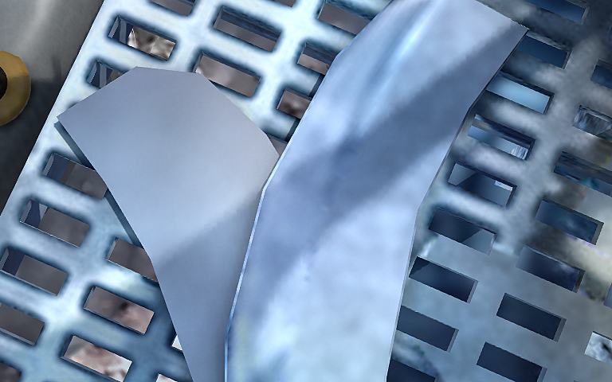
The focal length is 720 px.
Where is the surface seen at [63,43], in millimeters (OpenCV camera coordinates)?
(-235, -143, 695)

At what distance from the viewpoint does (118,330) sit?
267mm

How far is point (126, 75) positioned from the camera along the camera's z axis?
27.2cm

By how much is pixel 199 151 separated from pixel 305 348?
3.26 inches

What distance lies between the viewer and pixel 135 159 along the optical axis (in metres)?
0.269

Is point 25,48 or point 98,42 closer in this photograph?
point 98,42

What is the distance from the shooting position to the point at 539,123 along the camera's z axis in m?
0.278

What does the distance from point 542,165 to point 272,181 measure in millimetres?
104

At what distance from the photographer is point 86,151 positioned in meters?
0.269

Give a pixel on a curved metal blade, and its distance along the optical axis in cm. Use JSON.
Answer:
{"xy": [343, 251], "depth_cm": 26.2}

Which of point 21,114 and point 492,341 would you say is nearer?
point 492,341

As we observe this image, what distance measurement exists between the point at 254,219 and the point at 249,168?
1.9 centimetres

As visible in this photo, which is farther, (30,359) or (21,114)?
(21,114)

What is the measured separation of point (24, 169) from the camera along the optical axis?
0.895 feet

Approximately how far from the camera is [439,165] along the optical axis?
0.266 meters

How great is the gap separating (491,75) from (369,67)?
0.046m

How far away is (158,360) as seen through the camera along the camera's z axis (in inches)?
10.46

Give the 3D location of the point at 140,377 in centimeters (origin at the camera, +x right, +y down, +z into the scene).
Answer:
(-6.1, 6.9, 26.5)
